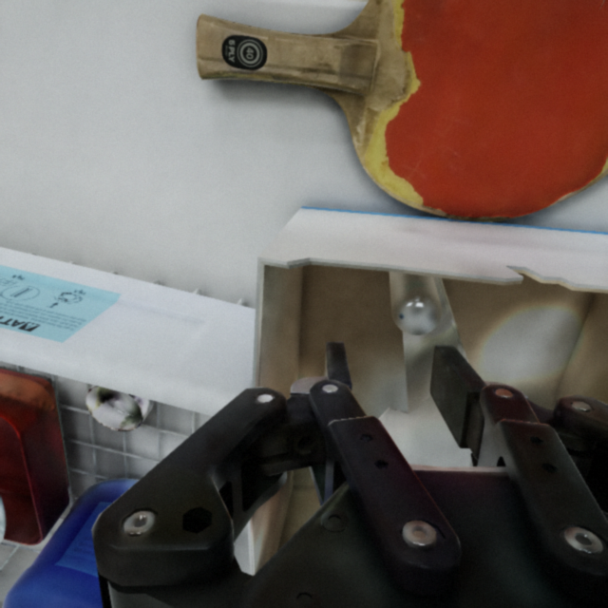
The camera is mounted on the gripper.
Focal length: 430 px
What's the spatial distance between pixel <521, 241> and the white dish rack near <40, 327> in mm?
Answer: My estimate is 269 millimetres.
Can you see whether pixel <126, 600> or the white dish rack near <40, 327> is farther from the camera?
Answer: The white dish rack near <40, 327> is the farther one.
Need to know the nearer one: pixel <299, 572> or pixel <465, 101>.
Answer: Pixel <299, 572>.
Estimate depth: pixel <521, 241>. (in mm)
Answer: Roughly 233 millimetres from the viewpoint.
